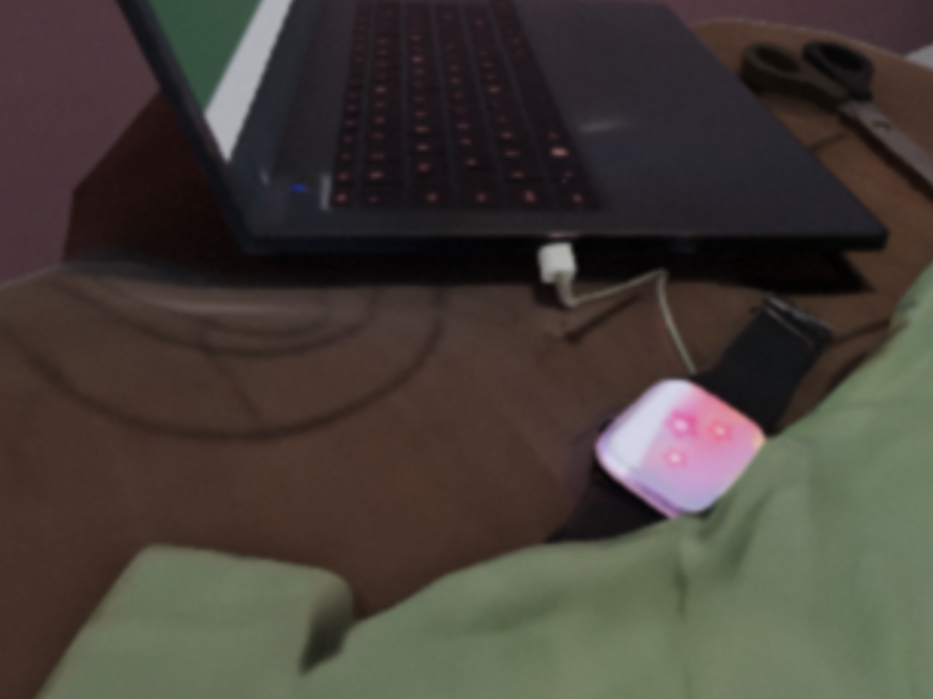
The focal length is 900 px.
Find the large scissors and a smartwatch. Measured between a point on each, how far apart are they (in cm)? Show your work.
Large scissors: at (825, 71), depth ~ 50.3 cm
Smartwatch: at (733, 411), depth ~ 25.0 cm
Gap across the image ~ 17.7 cm
Depth gap = 50.3 - 25.0 = 25.3 cm
Distance = sqrt(gap across the image**2 + depth gap**2) = sqrt(17.7**2 + 25.3**2) = 30.9 cm
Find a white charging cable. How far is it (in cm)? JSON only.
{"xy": [560, 259], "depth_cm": 30.0}
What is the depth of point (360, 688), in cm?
17.6
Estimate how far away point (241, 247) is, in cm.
29.1
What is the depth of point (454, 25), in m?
0.515
